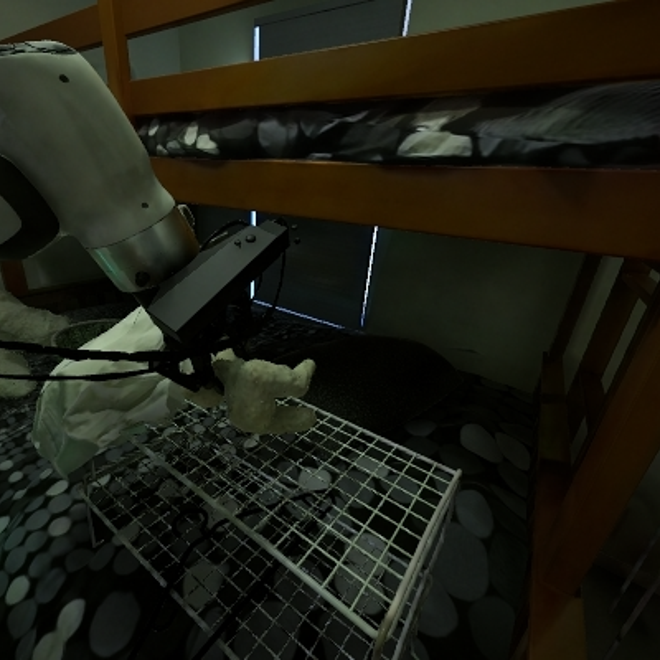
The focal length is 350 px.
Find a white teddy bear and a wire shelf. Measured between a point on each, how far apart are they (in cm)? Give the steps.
White teddy bear: at (259, 388), depth: about 39.3 cm
Wire shelf: at (396, 603), depth: about 27.1 cm
Difference across the image: about 19.0 cm
Depth difference = 39.3 - 27.1 = 12.2 cm
Total distance = sqrt(difference across the image^2 + depth difference^2) = sqrt(19.0^2 + 12.2^2) = 22.6 cm
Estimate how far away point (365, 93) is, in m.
0.500
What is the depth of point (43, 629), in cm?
57.3
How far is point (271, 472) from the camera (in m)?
0.878
